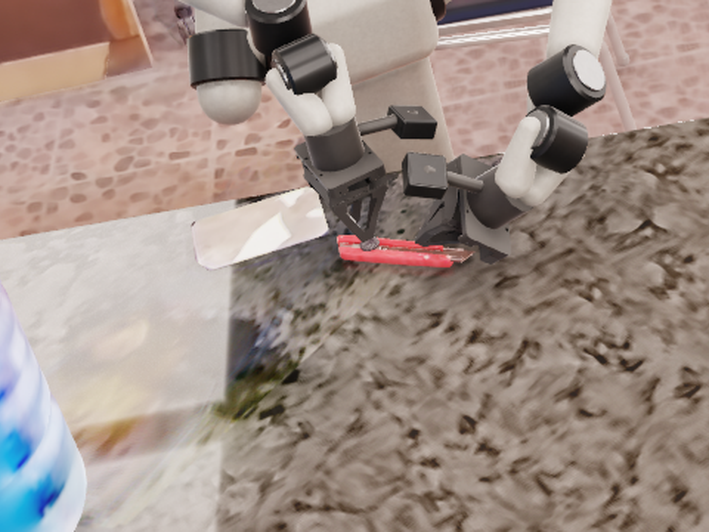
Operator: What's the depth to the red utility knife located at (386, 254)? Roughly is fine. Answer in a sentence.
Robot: The picture puts the red utility knife located at (386, 254) at a depth of 2.1 metres.
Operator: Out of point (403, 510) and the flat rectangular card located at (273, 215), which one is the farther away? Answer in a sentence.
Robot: Of point (403, 510) and the flat rectangular card located at (273, 215), the more remote from the camera is the flat rectangular card located at (273, 215).
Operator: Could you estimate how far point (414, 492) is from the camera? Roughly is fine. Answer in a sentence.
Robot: The camera sees point (414, 492) at a depth of 1.8 metres.
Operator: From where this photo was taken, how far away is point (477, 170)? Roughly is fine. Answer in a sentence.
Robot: Point (477, 170) lies at roughly 2.0 metres from the camera.
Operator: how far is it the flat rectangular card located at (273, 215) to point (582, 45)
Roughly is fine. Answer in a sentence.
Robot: distance from the flat rectangular card located at (273, 215) to point (582, 45) is roughly 0.4 metres
